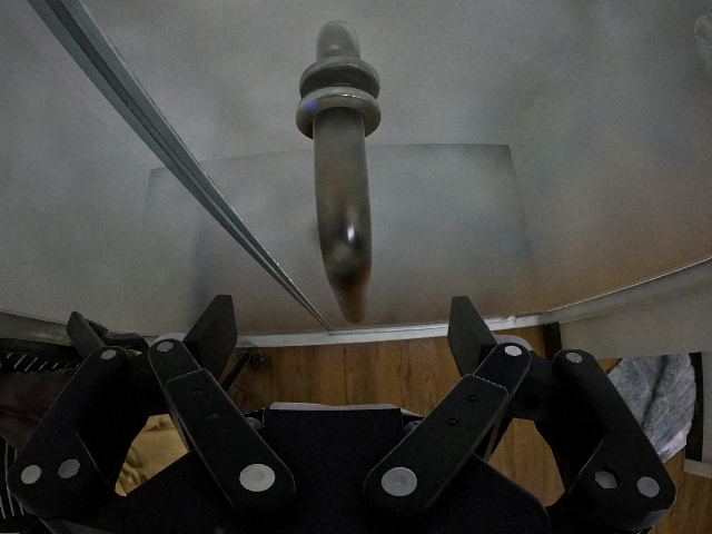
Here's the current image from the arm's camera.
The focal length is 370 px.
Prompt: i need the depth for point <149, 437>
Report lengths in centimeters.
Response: 63.4 cm

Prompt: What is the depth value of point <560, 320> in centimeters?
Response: 111.7 cm

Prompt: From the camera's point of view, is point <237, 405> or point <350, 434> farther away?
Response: point <237, 405>

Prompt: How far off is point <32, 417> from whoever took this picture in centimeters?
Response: 45.2 cm

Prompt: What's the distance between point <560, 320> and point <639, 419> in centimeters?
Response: 66.1 cm

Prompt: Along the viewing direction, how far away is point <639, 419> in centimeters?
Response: 112.8 cm

